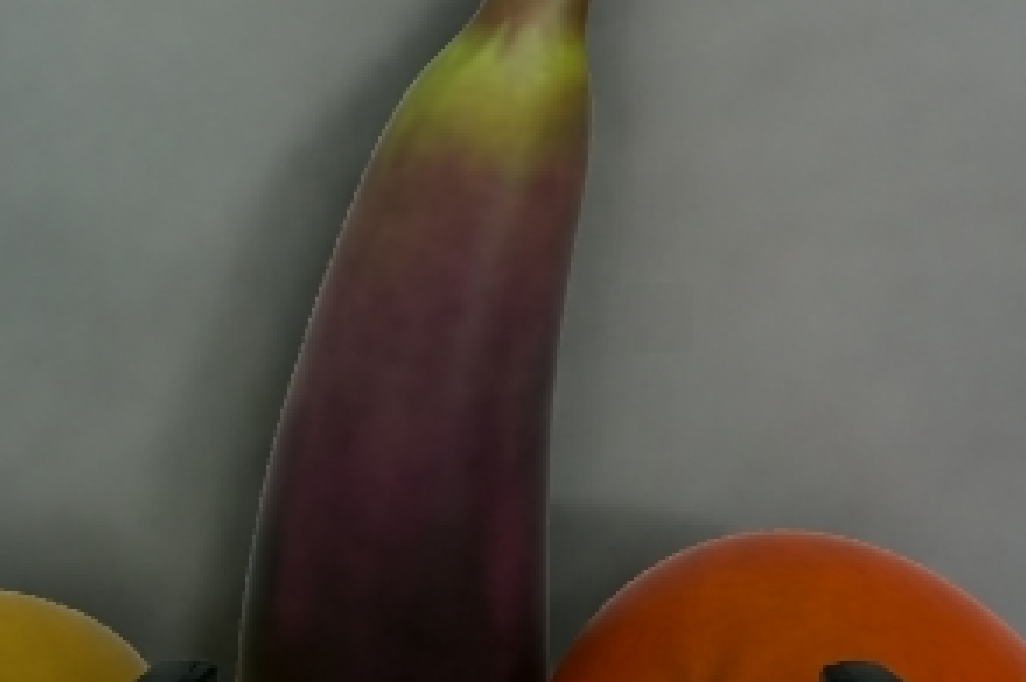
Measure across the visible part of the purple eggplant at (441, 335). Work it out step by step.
True size ≈ 3.4 cm
Opposite edges: (308, 325), (559, 345)
Size in the image = √((559 - 308)² + (345 - 325)²) = 252 px
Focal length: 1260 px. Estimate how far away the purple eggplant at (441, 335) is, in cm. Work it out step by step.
Depth = focal length · true size / size in the image = 1260 · 3.4 / 252 = 17.0 cm
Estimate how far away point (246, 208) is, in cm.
19.4
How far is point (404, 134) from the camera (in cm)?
16.7
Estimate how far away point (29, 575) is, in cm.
20.5
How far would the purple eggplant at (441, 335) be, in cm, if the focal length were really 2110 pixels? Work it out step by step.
Depth = focal length · true size / size in the image = 2110 · 3.4 / 252 = 28.5 cm
